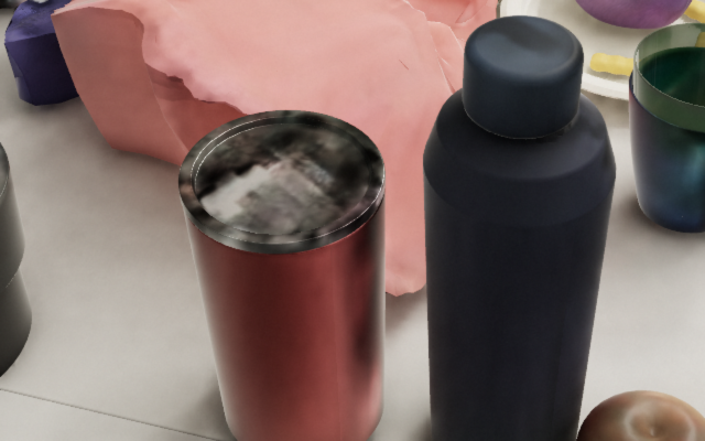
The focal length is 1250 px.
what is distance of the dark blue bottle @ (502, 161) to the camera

17.5 in

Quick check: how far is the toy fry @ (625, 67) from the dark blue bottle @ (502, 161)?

14.3 in

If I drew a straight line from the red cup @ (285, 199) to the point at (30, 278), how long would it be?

9.0 in

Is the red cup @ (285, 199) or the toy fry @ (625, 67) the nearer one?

The red cup

